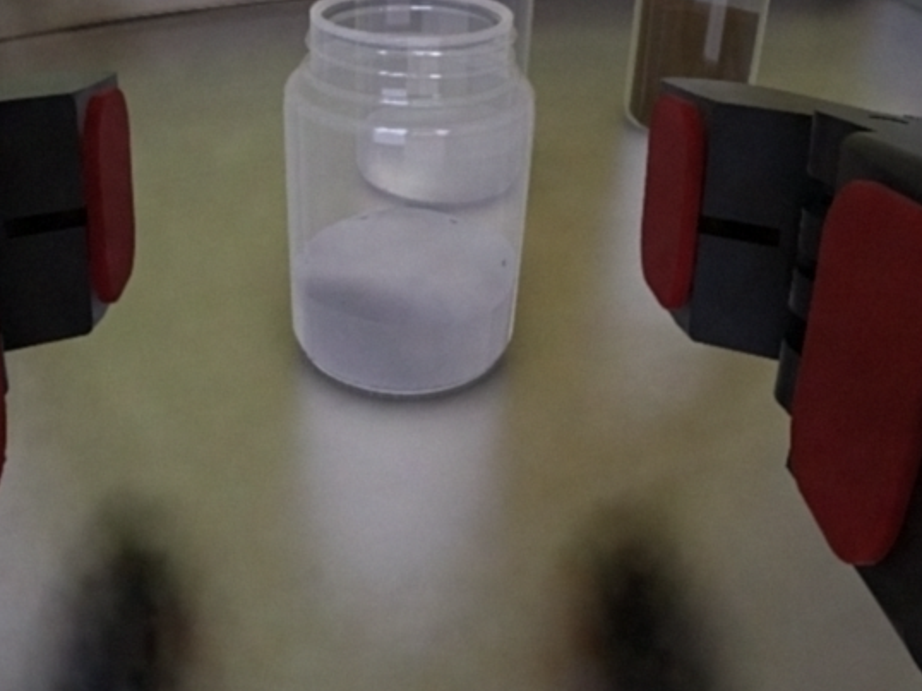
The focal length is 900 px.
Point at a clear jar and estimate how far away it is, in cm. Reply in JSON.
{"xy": [429, 62], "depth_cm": 16.0}
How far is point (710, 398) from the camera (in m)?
0.20
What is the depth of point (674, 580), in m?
0.15
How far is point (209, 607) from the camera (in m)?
0.15
